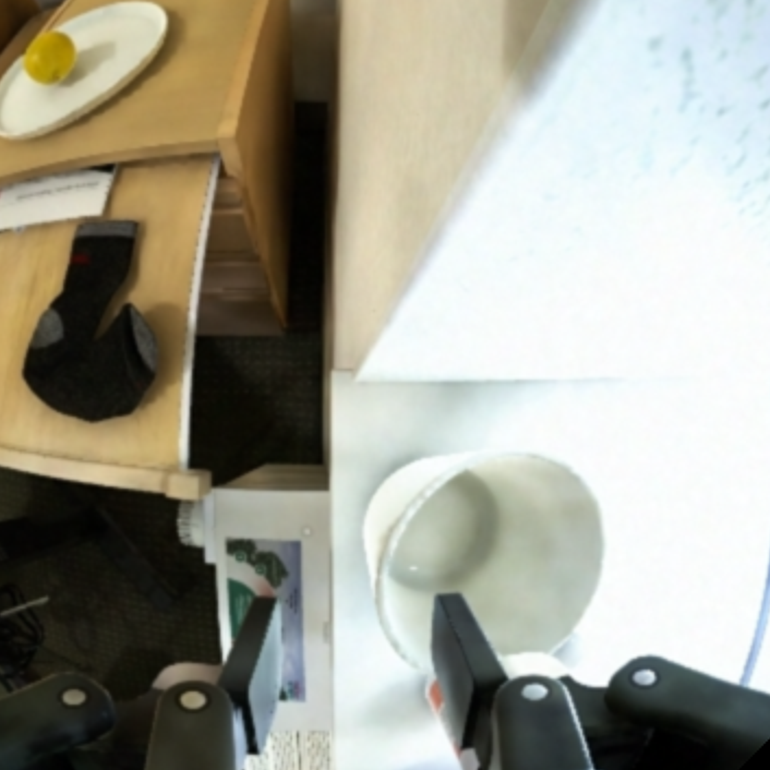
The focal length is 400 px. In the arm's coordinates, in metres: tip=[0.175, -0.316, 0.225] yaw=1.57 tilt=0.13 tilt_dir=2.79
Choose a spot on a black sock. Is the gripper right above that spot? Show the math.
Black sock: at (110, 374)
Going straight down, the gripper lands at: (339, 525)
Gap right in the picture ≈ -0.187 m
Gap up in the picture ≈ 0.094 m
Picture right, in the arm's axes = (cos(yaw), sin(yaw)) = (cos(1.57), sin(1.57)) = (0.001, 1.000)
Picture up, in the arm's axes = (-sin(yaw), cos(yaw)) = (-1.000, 0.001)
Move = gap right * picture right + gap up * picture up = -0.187 * (0.001, 1.000) + 0.094 * (-1.000, 0.001) = (-0.094, -0.187) m
Goal = tip + move = (0.175, -0.316) + (-0.094, -0.187) = (0.081, -0.503) m
Distance to move = sqrt((-0.094)^2 + (-0.187)^2) = 0.209 m
Lined up (within 0.02 m)? 0.209 >= 0.02, so no
